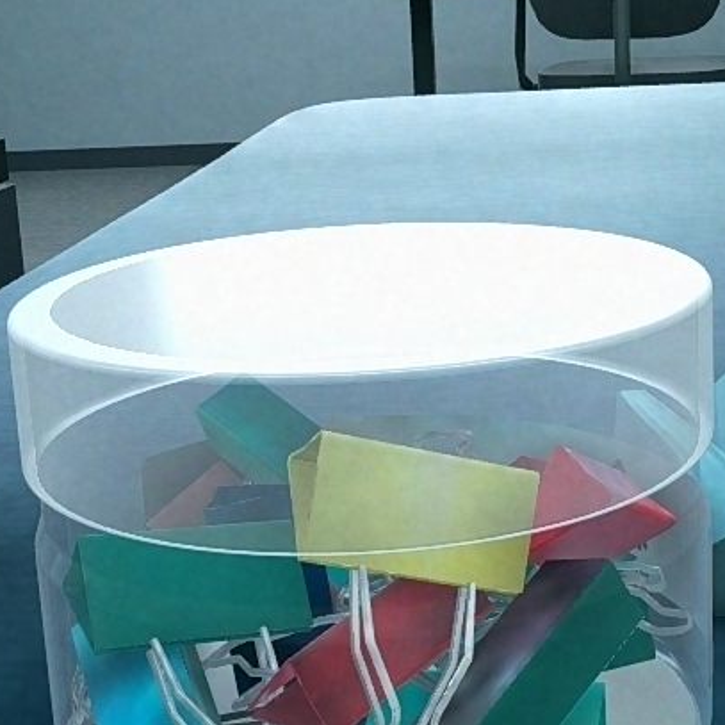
From where the picture was taken, the point at 715,610 is about 282 mm away.
Seen from the camera, the point at 715,521 lies at a depth of 284 mm.
The vector from the point at 9,250 to the point at 722,481 has a length of 627 mm.
Of the point at 718,505 and the point at 9,250, the one nearer the lens is the point at 718,505.
The distance from the camera to the point at 711,456 is 307 mm.
The point at 722,458 lies at roughly 306 mm from the camera.
The depth at the point at 722,481 is 296 mm.
